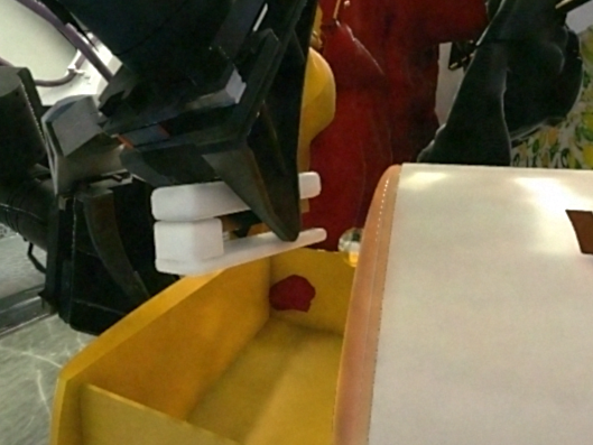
**how much farther is the point at (164,385) compared to the white elongated block at (209,209)
A rough figure will do. Answer in a sentence.**
Along the optical axis, the point at (164,385) lies beyond the white elongated block at (209,209) by 5 cm.

**For this image, determine the depth of the black garment at (539,85). A rough figure will do. Answer in a sentence.**
The estimated depth of the black garment at (539,85) from the camera is 33 cm.

**Could you estimate how much farther the point at (131,211) is from the camera than the point at (547,178)? A rough figure will do. Answer in a sentence.**
From the viewpoint, the point at (131,211) is farther than the point at (547,178) by approximately 10 cm.

**How much distance lies between the point at (547,178) and the white elongated block at (209,209), point to point? A rough figure will do. Answer in a sentence.**
Going straight from the point at (547,178) to the white elongated block at (209,209) covers 13 cm.

